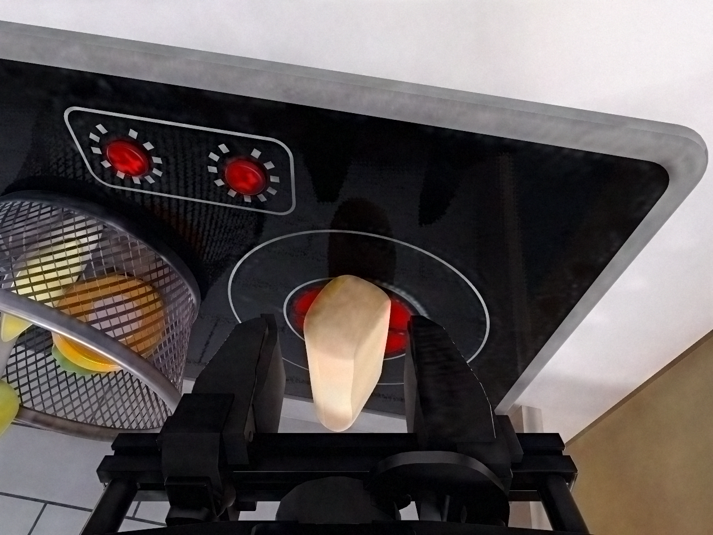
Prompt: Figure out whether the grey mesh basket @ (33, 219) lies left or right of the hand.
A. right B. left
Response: B

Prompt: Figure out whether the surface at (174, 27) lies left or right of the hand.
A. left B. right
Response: A

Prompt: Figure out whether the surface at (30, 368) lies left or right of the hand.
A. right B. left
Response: B

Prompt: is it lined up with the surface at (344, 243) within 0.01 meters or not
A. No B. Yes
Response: A

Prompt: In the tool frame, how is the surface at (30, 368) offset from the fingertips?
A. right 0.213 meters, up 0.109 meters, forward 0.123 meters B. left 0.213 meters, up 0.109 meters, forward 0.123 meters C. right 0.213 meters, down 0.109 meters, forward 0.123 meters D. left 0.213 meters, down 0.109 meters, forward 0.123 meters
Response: D

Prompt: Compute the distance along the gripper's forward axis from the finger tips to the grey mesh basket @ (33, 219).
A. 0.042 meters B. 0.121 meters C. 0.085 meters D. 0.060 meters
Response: A

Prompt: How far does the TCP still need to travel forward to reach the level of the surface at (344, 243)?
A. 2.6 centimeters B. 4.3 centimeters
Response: A

